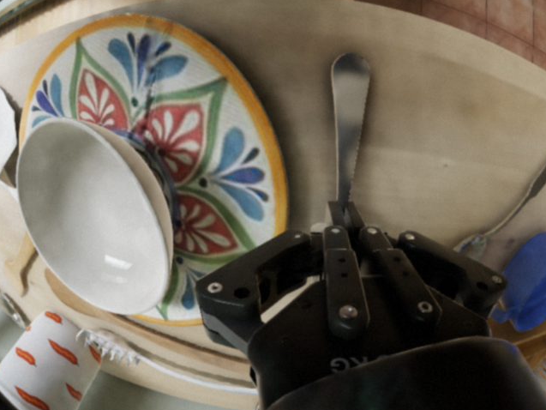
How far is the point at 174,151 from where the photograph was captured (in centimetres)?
16.6

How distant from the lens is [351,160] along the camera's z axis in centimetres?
14.6

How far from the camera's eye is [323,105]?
0.495 feet

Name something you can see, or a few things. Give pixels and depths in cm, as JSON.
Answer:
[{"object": "blue cup", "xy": [539, 274], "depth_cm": 13.9}, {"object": "white napkin", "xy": [3, 137], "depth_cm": 17.2}, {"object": "wooden spoon", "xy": [55, 284], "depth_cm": 25.5}, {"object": "utensil", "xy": [109, 339], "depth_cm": 26.8}, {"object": "white bowl", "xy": [99, 188], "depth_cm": 17.7}, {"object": "metal spoon", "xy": [477, 247], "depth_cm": 17.7}]

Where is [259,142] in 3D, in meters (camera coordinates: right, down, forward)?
(-0.008, -0.035, 0.147)

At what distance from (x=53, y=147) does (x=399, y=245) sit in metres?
0.229

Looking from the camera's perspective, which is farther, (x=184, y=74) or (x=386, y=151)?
(x=386, y=151)

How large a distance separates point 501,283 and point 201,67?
18.4 centimetres

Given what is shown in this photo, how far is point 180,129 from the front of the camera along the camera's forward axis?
15.8cm

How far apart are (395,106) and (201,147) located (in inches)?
4.96

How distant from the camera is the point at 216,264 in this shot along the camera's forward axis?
195mm

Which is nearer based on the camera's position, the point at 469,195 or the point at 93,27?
the point at 93,27

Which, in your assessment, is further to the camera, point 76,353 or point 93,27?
point 76,353

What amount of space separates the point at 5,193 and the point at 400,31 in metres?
0.447

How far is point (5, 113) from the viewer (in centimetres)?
16.4

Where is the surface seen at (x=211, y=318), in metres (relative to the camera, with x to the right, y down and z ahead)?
(-0.022, 0.040, 0.085)

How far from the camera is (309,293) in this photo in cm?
8.6

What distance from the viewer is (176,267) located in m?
0.208
